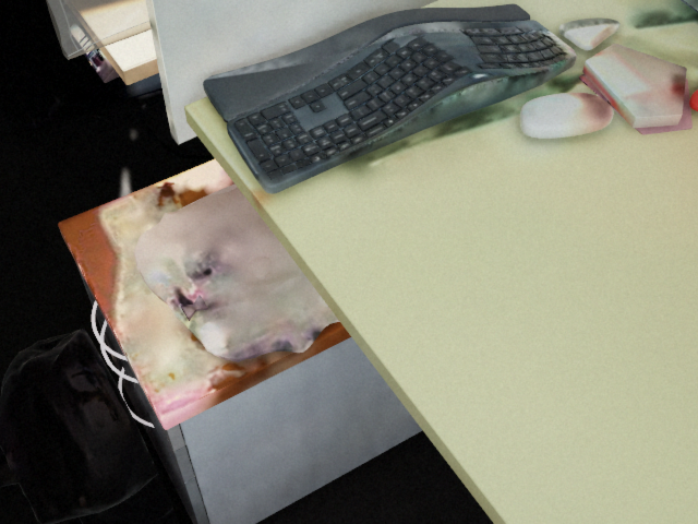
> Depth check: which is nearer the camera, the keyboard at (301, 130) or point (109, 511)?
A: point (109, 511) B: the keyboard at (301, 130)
B
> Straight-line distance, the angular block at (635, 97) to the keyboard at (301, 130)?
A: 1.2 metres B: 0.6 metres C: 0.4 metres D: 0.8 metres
C
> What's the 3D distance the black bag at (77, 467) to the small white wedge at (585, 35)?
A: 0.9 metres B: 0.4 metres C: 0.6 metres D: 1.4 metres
A
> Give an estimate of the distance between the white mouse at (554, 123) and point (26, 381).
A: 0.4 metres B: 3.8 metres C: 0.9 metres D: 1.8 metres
C
